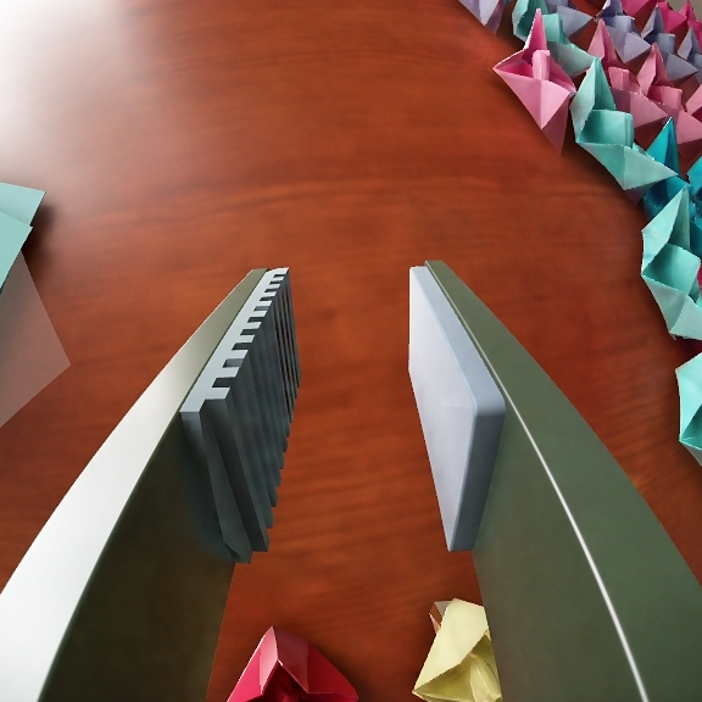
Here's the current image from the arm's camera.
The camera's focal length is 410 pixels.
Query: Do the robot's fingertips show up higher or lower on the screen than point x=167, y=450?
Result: higher
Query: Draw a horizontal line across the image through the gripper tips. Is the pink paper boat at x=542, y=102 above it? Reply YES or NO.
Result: YES
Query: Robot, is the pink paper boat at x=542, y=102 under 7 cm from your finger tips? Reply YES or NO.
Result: NO
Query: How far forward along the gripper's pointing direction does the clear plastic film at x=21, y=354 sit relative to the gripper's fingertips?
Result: ~2.5 cm
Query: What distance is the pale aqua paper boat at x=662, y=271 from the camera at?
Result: ~15.0 cm
